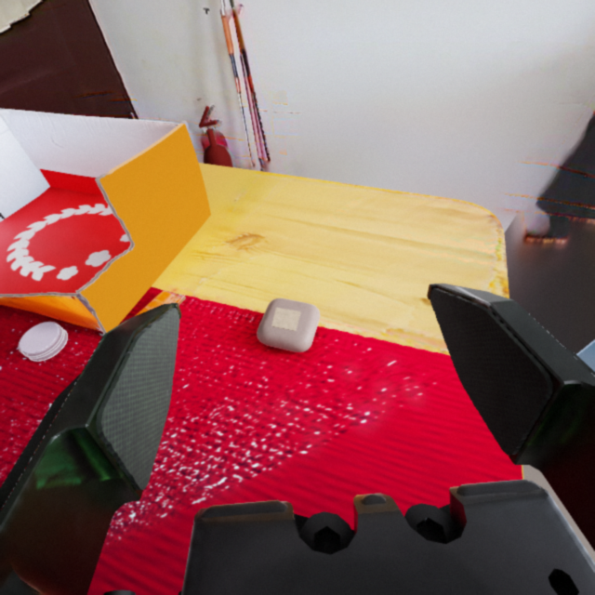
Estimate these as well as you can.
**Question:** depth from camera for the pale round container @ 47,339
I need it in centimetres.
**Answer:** 31.3 cm.

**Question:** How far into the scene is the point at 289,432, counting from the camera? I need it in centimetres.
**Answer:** 25.9 cm.

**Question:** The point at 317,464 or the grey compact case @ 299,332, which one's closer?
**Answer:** The point at 317,464.

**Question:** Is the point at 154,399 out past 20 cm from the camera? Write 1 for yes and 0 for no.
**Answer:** 0

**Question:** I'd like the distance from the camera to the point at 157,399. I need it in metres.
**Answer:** 0.085 m.

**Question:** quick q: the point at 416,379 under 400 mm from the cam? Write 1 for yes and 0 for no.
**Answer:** 1

